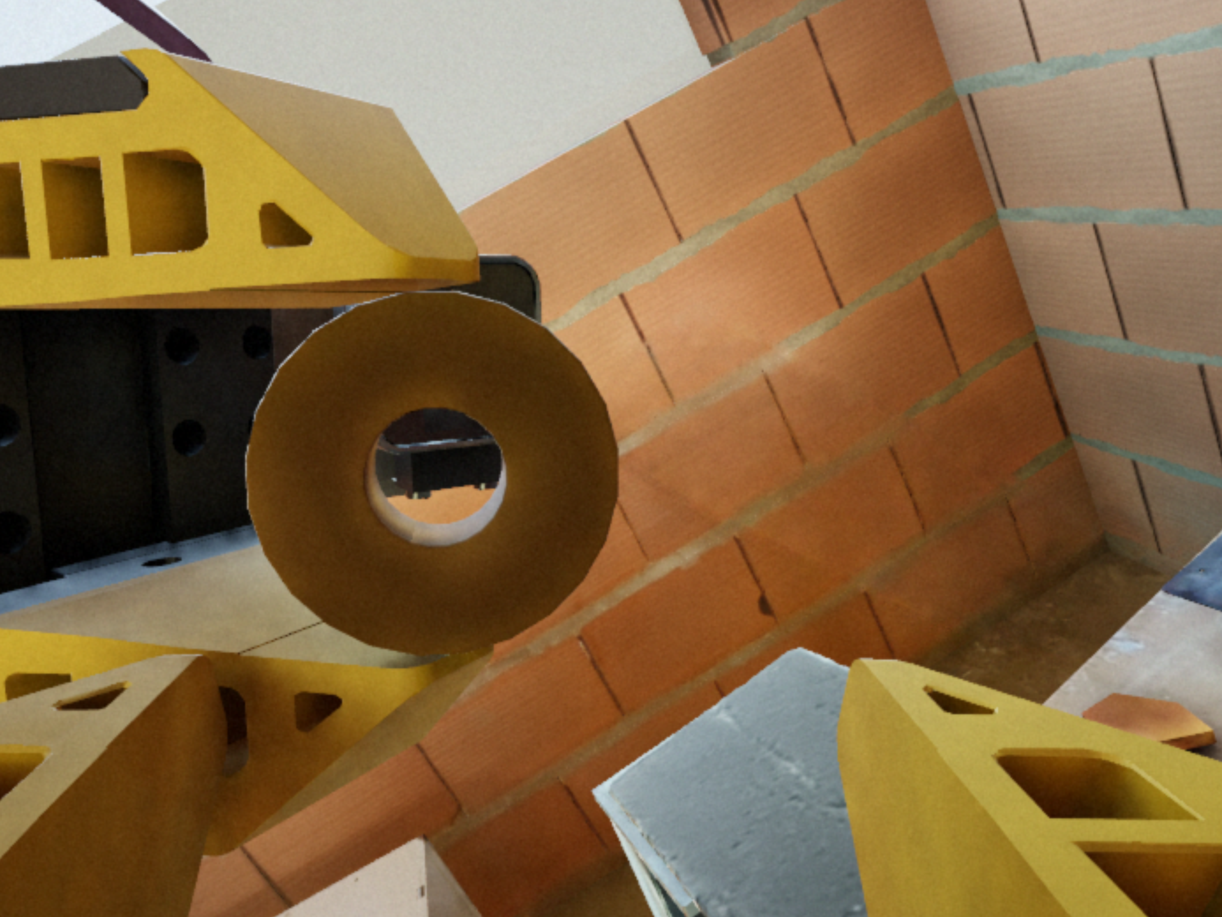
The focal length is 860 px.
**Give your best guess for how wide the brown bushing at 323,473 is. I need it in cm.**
3.7

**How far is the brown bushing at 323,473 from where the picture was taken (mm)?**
84

